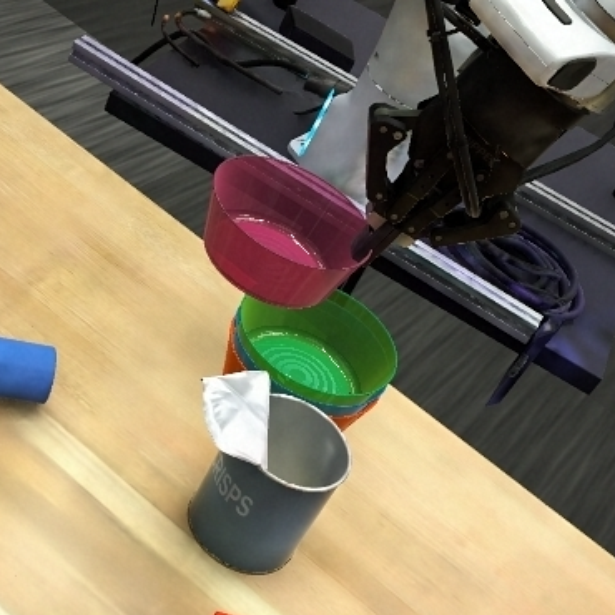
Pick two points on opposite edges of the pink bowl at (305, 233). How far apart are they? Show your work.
Real span ≈ 10.4 cm
Edges: (209, 198), (353, 270)
Span in the image = sqrt((353 - 209)^2 + (270 - 198)^2) = 161 px
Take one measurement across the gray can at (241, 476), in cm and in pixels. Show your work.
Real span ≈ 11.0 cm
Edges: (196, 541), (296, 397)
Span in the image = sqrt((296 - 196)^2 + (541 - 397)^2) = 175 px
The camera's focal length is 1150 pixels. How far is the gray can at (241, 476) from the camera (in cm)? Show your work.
Distance = focal length * real span / span in the image = 1150 * 11.0 / 175 = 72.3 cm
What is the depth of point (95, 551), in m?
0.695
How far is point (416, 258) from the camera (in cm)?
119.4
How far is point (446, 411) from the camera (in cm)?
260.8
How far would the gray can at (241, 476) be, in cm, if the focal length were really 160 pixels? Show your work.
Distance = focal length * real span / span in the image = 160 * 11.0 / 175 = 10.1 cm
